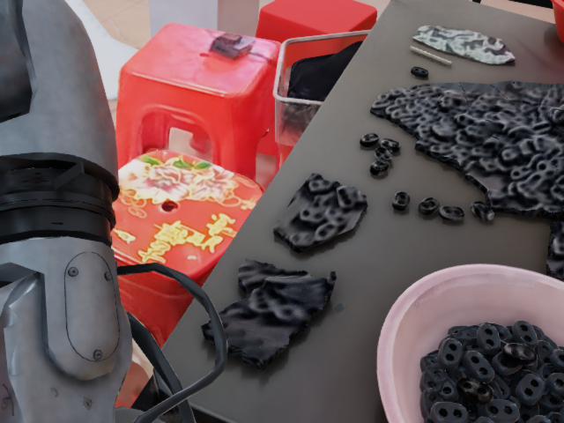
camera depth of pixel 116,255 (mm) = 769
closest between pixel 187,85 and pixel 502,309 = pixel 502,309
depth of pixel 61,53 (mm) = 243
